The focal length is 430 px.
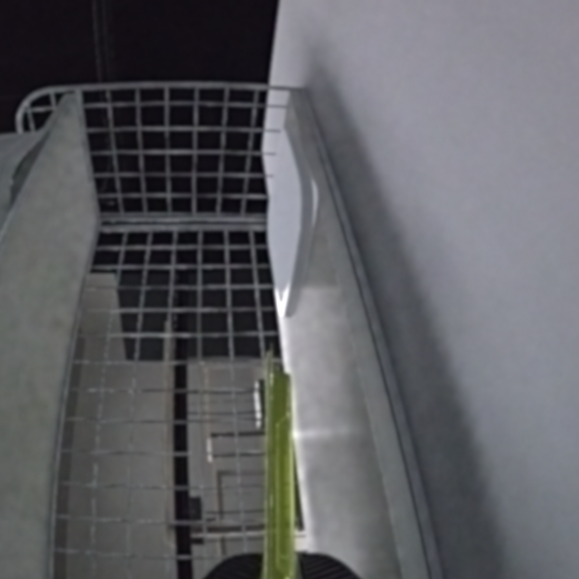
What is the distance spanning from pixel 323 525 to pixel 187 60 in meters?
1.251

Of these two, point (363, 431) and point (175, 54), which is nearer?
point (363, 431)

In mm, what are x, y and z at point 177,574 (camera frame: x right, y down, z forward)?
(-240, 636, 795)

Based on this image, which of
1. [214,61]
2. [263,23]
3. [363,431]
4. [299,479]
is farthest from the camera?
[214,61]

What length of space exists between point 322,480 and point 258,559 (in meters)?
0.110

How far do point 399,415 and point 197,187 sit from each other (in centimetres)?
144.7

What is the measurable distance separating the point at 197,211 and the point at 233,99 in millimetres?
434

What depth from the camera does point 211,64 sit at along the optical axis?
1143 millimetres

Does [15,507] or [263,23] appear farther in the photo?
[263,23]

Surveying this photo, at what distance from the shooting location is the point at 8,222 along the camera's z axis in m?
0.197

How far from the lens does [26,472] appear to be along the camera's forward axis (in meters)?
0.213

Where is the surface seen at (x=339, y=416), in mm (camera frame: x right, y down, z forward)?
(24, 60, 197)

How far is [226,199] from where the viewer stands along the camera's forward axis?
5.172ft

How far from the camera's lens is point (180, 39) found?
1.034 meters

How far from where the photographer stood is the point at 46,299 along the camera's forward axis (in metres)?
0.268

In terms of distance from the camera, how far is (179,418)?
1.045 metres

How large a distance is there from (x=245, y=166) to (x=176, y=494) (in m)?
1.042

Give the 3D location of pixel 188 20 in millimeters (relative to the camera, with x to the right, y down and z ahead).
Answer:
(-273, -734, 1002)

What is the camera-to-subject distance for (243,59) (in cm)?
114.8

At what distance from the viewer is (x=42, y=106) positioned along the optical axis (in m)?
1.135

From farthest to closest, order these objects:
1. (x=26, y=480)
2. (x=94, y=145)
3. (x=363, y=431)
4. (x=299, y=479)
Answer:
(x=94, y=145), (x=299, y=479), (x=26, y=480), (x=363, y=431)

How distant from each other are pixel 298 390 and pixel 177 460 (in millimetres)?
811

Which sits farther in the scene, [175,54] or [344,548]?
[175,54]
